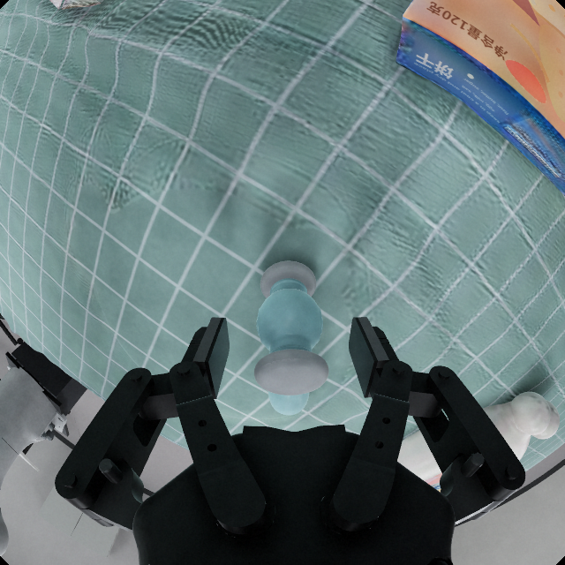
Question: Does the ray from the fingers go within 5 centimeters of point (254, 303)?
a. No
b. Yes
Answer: b

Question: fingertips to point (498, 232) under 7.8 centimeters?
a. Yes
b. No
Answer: b

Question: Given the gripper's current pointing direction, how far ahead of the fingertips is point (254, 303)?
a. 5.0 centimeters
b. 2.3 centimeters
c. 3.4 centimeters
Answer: a

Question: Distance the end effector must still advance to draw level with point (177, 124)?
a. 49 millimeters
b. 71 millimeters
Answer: a

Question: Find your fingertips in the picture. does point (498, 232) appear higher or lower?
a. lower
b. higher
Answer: b

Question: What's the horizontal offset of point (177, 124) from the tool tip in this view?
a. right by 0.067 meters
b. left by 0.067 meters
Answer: b

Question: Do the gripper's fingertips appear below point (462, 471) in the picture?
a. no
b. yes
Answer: a

